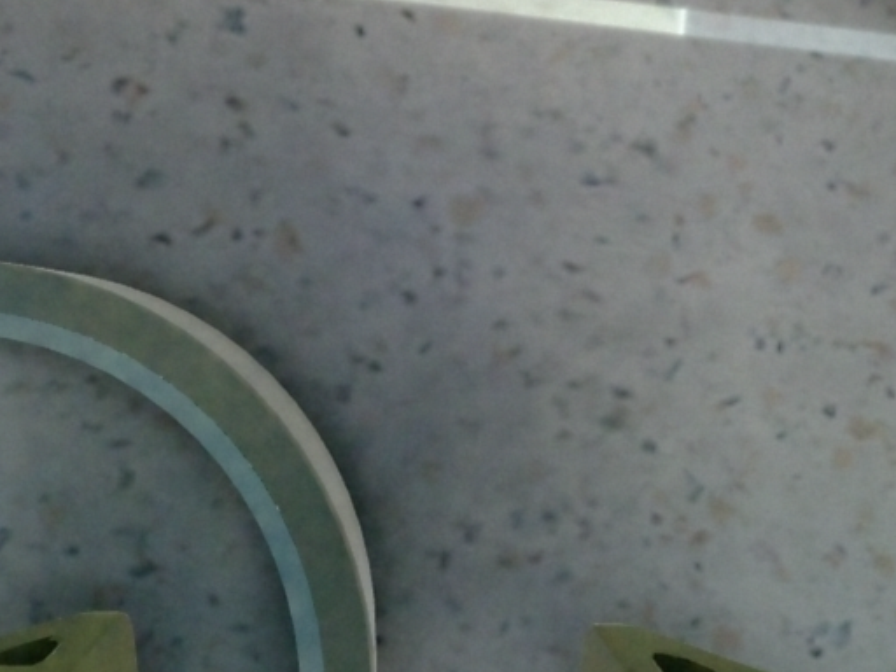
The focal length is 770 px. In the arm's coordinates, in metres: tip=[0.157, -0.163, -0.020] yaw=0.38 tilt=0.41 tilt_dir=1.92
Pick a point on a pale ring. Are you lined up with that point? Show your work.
Pale ring: pixel (200, 364)
Spot straight below the gripper: (357, 617)
Error right in the image ≈ -0.017 m
Error up in the image ≈ 0.032 m
Image right, in the arm's axes = (cos(yaw), sin(yaw)) = (cos(0.38), sin(0.38)) = (0.929, 0.371)
Image up, in the arm's axes = (-sin(yaw), cos(yaw)) = (-0.371, 0.929)
Move = error right × image right + error up × image up = -0.017 × (0.929, 0.371) + 0.032 × (-0.371, 0.929) = (-0.028, 0.023) m
Target = tip + move = (0.157, -0.163) + (-0.028, 0.023) = (0.129, -0.140) m
Distance to move = √((-0.028)² + 0.023²) = 0.036 m
Lined up (within 0.02 m)? 0.036 ≥ 0.02, so no
